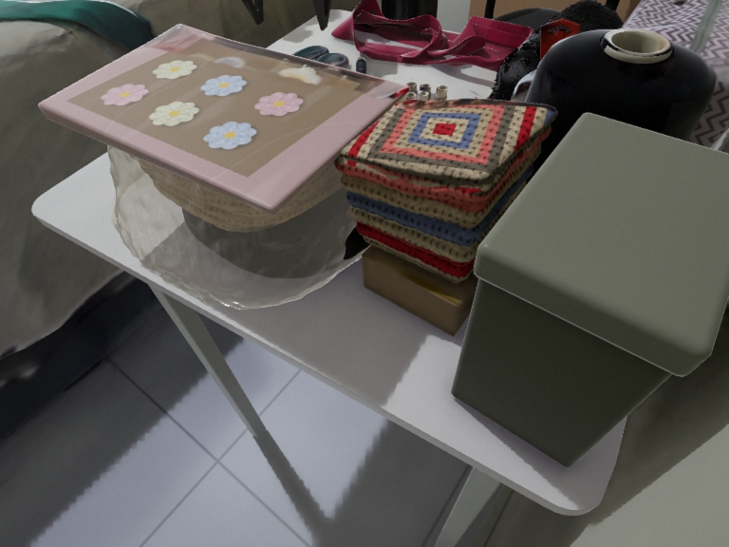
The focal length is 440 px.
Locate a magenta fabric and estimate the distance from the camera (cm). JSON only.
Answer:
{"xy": [479, 38], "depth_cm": 62.8}

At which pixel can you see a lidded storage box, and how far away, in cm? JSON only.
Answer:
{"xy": [649, 275], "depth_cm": 18.4}

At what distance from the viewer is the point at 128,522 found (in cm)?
94.9

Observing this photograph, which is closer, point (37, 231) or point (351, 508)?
point (37, 231)

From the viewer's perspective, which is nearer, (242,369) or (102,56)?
(102,56)

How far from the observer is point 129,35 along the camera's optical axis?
81.0 centimetres

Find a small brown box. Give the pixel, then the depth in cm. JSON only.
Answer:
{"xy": [427, 300], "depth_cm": 34.3}

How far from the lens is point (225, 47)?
408 millimetres

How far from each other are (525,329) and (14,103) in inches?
34.84

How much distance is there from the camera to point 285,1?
107.0 cm

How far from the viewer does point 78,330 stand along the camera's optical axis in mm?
1099

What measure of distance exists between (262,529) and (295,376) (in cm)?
34.9

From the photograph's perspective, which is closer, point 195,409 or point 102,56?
point 102,56

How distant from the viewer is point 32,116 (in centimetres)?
75.7

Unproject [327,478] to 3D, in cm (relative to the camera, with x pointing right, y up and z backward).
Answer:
(-8.4, -45.6, -98.8)

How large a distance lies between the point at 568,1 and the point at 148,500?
207.4 cm

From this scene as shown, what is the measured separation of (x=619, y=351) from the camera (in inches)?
7.52

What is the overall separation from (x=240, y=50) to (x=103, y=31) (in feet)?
1.815

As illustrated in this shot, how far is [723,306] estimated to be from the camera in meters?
0.174

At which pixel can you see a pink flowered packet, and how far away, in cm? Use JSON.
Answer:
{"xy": [218, 111], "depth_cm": 33.7}

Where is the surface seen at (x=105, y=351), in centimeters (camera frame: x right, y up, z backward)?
(-69.9, -21.2, -119.7)
